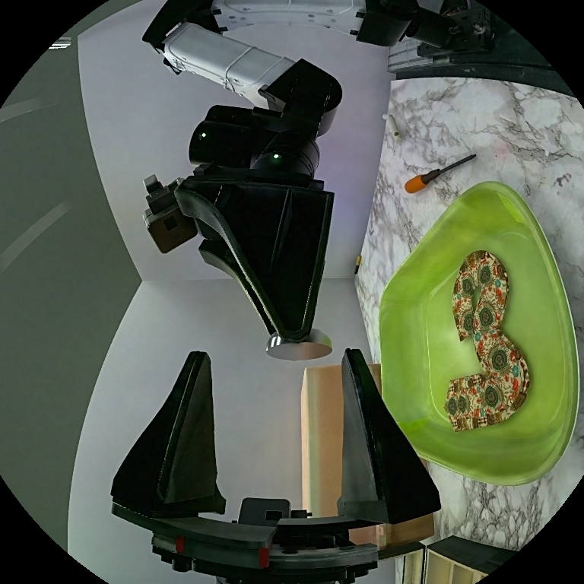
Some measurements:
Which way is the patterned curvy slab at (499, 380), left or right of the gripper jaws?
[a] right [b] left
a

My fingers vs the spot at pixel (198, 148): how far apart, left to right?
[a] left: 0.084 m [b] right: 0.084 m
a

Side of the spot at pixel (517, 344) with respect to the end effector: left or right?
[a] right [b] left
a

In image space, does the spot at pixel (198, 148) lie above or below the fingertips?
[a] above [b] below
a

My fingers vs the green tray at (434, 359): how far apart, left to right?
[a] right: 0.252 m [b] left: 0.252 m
a

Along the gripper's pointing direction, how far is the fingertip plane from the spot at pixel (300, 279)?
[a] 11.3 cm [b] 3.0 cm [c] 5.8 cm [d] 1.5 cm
b

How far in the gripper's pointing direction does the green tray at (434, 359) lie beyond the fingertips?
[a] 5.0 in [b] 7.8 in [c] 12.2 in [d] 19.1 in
a

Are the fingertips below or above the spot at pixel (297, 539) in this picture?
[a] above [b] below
a

